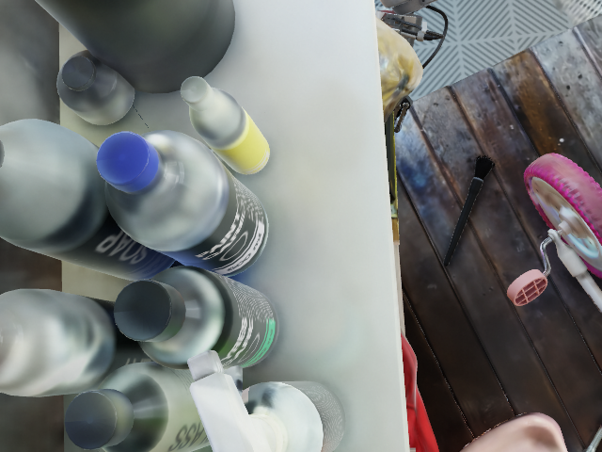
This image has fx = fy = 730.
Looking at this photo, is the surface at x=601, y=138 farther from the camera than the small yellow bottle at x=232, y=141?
Yes.
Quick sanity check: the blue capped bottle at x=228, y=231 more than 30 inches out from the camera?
No.
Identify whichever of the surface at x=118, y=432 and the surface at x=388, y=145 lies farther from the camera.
The surface at x=388, y=145.
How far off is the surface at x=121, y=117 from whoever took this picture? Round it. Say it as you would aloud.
Twenty-seven inches.
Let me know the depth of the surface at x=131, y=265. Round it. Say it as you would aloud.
Twenty-three inches.
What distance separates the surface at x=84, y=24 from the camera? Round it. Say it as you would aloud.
Twenty-two inches.
